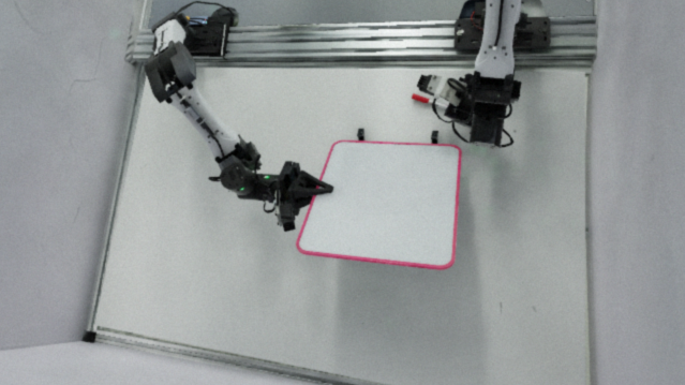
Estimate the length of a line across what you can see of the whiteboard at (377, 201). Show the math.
Actual size ≈ 28.2 cm
Endpoints: (312, 197), (458, 208)
Size in the image = √((458 − 312)² + (208 − 197)²) = 146 px
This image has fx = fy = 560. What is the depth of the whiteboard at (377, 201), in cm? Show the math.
Depth = focal length × actual size / size in the image = 560 × 28.2 / 146 = 108.2 cm
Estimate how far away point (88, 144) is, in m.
1.450
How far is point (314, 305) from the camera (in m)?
1.266
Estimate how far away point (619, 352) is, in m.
0.908
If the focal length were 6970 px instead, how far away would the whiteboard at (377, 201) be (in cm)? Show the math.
Depth = focal length × actual size / size in the image = 6970 × 28.2 / 146 = 1346.3 cm
